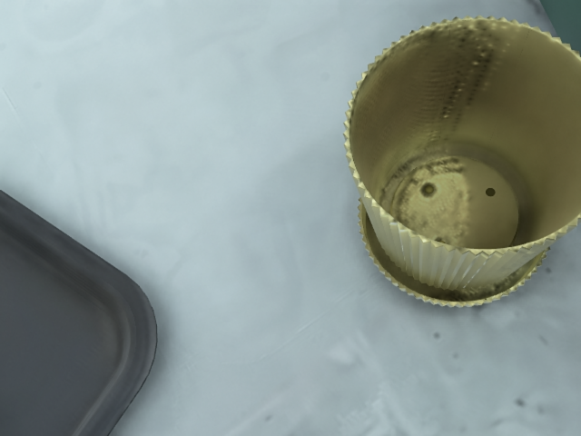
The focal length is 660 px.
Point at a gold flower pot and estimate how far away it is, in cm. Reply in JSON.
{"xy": [444, 113], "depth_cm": 30.9}
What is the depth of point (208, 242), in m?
0.342
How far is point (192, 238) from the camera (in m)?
0.344
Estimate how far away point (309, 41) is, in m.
0.377
